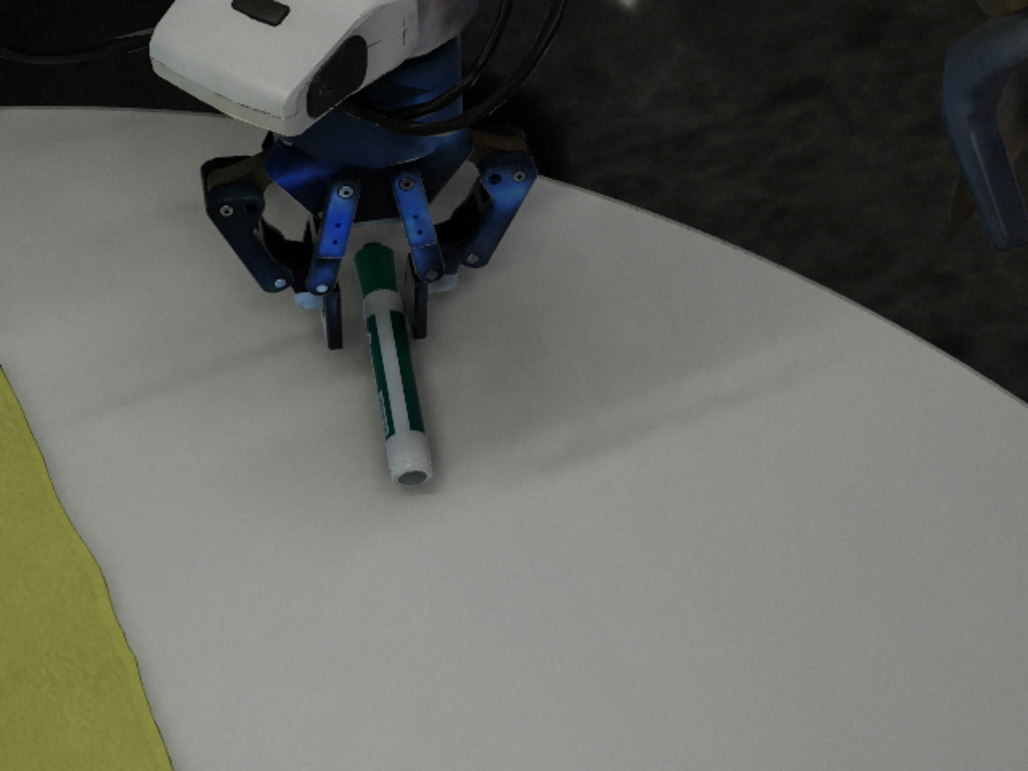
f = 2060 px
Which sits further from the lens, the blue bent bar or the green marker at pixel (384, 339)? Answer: the blue bent bar
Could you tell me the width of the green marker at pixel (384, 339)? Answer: approx. 18 millimeters
